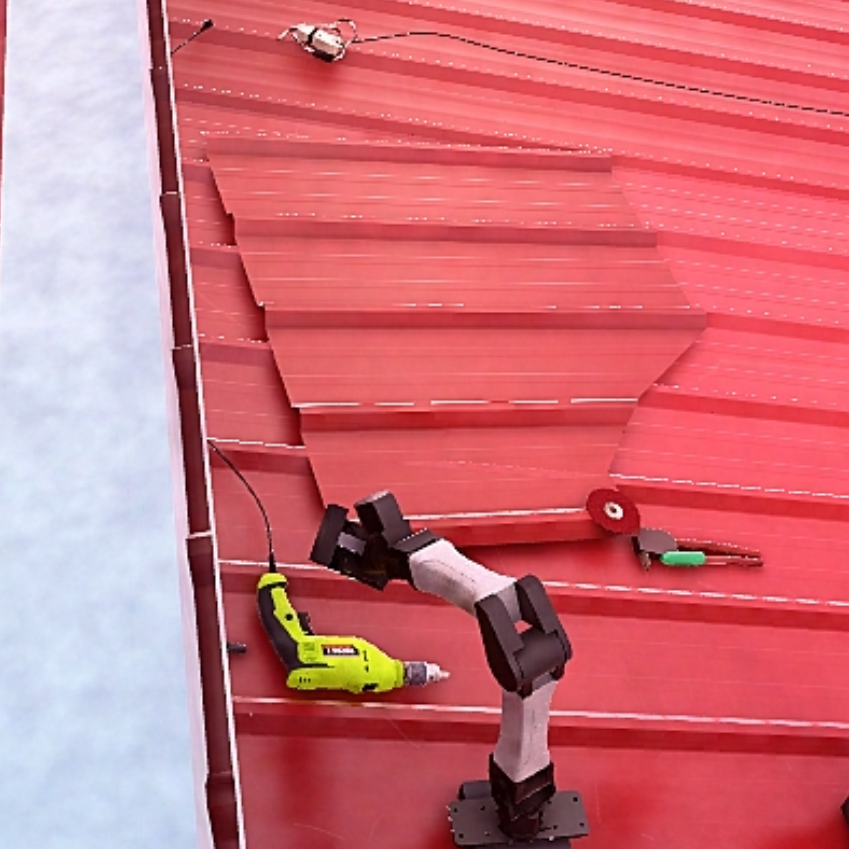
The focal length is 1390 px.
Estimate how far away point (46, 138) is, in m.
1.717
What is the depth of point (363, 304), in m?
2.751
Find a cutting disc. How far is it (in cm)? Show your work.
Position in the image: (602, 507)
Opposite edges: (593, 491), (633, 531)
Span in the image = sqrt((633 - 593)^2 + (531 - 491)^2) = 57 px
Actual span ≈ 10.2 cm
Depth = focal length * actual span / span in the image = 1390 * 10.2 / 57 = 248.7 cm
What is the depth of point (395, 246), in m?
2.941
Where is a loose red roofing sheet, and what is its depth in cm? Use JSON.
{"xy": [546, 255], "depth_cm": 305.2}
